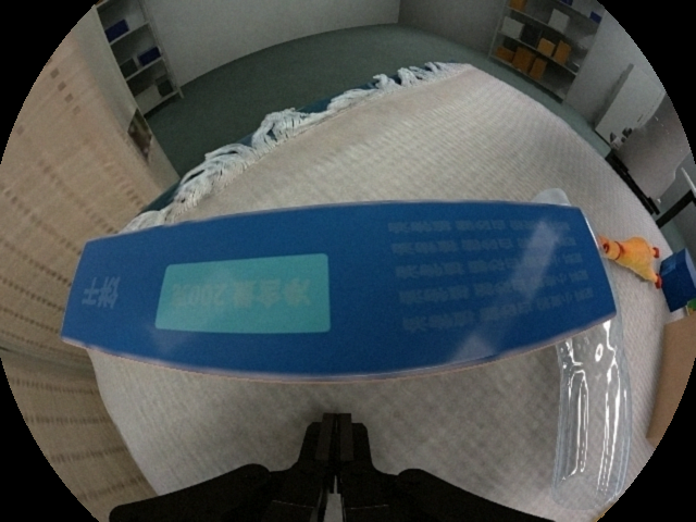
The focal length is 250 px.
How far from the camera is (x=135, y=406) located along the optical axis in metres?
0.112

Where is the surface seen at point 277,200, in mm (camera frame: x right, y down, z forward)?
(-55, -47, 185)

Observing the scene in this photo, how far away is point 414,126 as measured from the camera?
0.755 feet

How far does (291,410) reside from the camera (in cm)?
12.2

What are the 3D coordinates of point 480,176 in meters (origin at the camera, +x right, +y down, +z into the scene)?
(0.123, -0.079, 0.201)

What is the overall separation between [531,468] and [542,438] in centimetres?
2.3

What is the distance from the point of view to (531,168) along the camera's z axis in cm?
21.3

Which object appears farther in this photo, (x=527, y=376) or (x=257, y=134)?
(x=257, y=134)

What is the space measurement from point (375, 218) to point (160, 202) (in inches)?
9.44

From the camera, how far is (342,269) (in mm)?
55

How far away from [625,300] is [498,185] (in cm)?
20.4

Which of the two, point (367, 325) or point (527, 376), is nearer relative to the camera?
point (367, 325)

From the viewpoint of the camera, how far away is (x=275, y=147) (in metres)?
0.214

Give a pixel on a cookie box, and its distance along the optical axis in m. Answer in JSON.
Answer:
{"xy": [268, 264], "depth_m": 0.056}

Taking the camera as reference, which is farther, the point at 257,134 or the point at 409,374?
the point at 257,134

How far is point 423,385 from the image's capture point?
0.129 meters

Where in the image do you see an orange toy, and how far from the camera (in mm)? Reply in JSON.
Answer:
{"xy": [617, 252], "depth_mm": 150}

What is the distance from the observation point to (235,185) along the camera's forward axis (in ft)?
0.634

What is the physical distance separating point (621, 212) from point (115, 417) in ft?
2.037
